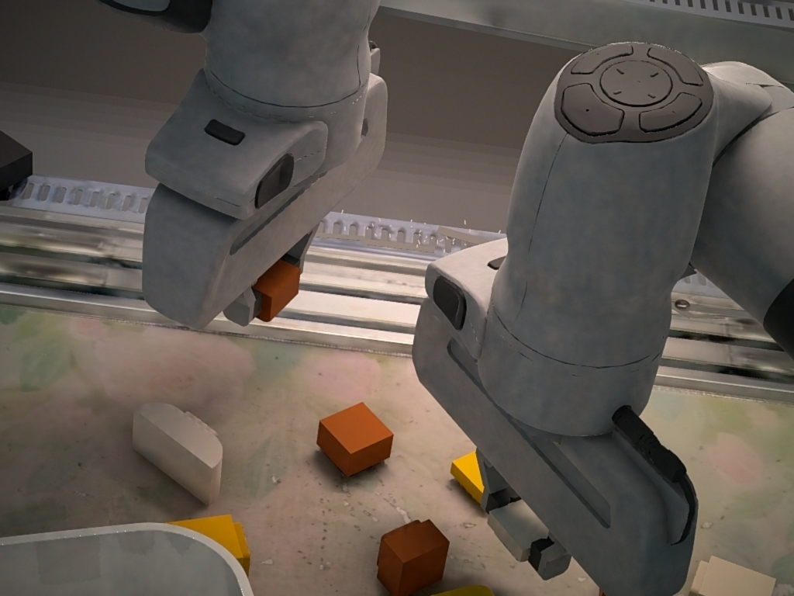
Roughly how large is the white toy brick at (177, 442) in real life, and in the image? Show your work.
Real span ≈ 6.5 cm
Edges: (134, 408), (220, 476)
Span in pixels = √((220 - 134)² + (476 - 408)²) = 110 px
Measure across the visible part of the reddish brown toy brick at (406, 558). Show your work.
Real span ≈ 4.6 cm
Edges: (376, 573), (448, 540)
Span in pixels = √((448 - 376)² + (573 - 540)²) = 79 px
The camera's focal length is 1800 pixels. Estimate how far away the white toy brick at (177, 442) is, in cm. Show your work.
Depth = focal length × real span / span in pixels = 1800 × 6.5 / 110 = 106.4 cm
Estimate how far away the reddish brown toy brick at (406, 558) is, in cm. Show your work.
Depth = focal length × real span / span in pixels = 1800 × 4.6 / 79 = 104.8 cm
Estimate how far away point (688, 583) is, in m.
1.02
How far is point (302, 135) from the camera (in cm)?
92.9
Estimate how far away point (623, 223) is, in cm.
78.9
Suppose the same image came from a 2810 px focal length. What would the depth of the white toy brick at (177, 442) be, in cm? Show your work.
Depth = focal length × real span / span in pixels = 2810 × 6.5 / 110 = 166.0 cm
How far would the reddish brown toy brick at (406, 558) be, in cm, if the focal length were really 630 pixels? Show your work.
Depth = focal length × real span / span in pixels = 630 × 4.6 / 79 = 36.7 cm
